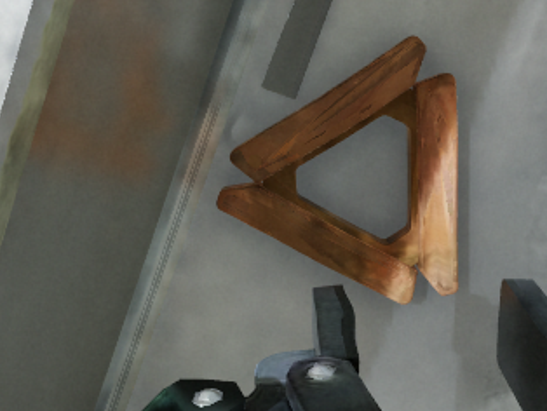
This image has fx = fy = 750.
Determine whether the brown triangular stand at x=429, y=216 is positioned at a distance of less than 11cm from the camera. Yes or no?
no
What's the distance from my viewpoint to the spot at pixel x=519, y=340? Use a full sentence.
From the look of it, the spot at pixel x=519, y=340 is 15.1cm from the camera.
I need to know if the spot at pixel x=351, y=105 is closer than 10cm to the camera. Yes or no?
no
